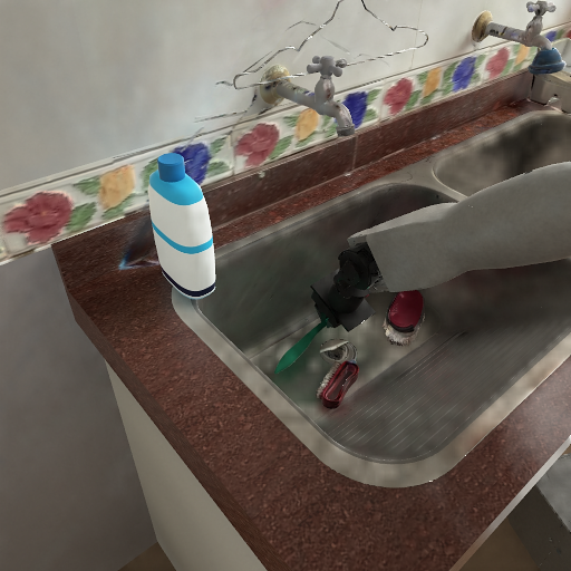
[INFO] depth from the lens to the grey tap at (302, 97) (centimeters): 76.7
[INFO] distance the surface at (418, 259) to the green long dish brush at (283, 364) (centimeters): 32.4
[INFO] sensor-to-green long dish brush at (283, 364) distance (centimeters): 89.9
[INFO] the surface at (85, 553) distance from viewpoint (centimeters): 113.6
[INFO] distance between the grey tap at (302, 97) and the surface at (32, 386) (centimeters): 59.5
